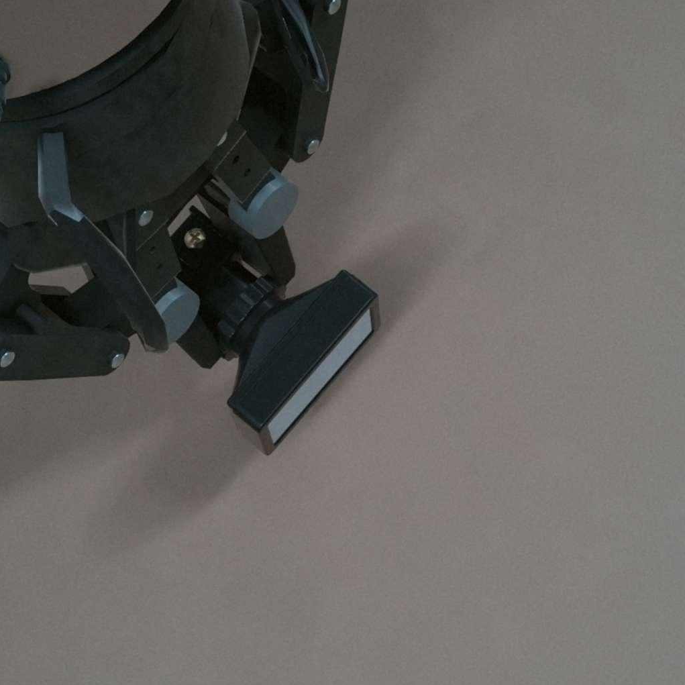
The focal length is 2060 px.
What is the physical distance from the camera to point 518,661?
609 mm

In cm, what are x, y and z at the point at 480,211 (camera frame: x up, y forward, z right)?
(4.1, 63.9, 4.3)

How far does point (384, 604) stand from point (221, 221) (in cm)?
12.8

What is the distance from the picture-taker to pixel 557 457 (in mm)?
622

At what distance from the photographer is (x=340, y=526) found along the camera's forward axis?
2.022ft

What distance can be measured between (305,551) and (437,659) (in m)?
0.05

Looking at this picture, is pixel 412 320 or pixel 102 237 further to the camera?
pixel 412 320

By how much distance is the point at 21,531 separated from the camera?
614 millimetres

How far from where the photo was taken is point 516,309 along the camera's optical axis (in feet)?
2.07

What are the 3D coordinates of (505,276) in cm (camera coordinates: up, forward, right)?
(2.0, 63.4, 5.0)

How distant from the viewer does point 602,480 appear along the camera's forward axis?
0.62 meters

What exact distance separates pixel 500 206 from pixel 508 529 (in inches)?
3.97

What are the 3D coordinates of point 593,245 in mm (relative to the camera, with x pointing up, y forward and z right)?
(30, 637, 78)

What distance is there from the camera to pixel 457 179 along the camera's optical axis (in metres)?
0.64

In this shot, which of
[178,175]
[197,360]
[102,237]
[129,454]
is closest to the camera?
[102,237]

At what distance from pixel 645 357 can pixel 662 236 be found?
0.04m

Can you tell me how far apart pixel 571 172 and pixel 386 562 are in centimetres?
13.5

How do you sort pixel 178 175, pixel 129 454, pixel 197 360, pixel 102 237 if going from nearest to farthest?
pixel 102 237 → pixel 178 175 → pixel 197 360 → pixel 129 454

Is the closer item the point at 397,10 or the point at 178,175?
the point at 178,175

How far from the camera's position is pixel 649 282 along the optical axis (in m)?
0.64

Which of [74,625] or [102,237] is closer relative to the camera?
[102,237]

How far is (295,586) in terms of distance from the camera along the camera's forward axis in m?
0.61

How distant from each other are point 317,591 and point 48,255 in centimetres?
17.3
